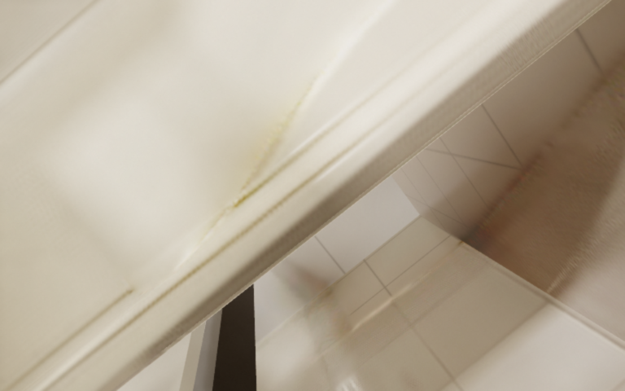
Report the depth value at the spot at pixel x=250, y=295.
Answer:
64.7cm or so.
I'd like the distance from the camera to the spot at pixel x=249, y=326.
Answer:
Roughly 55.7cm from the viewpoint.
Work out how far the spot at pixel x=211, y=342 is from the camera's viewpoint.
Answer:
I'd estimate 50.6cm.
which one is more distant the spot at pixel x=205, y=341 or the spot at pixel x=226, y=362
Answer:
The spot at pixel x=205, y=341 is more distant.
How much distance separates the camera from the spot at pixel x=254, y=344?
Answer:
Roughly 52.3cm from the viewpoint.
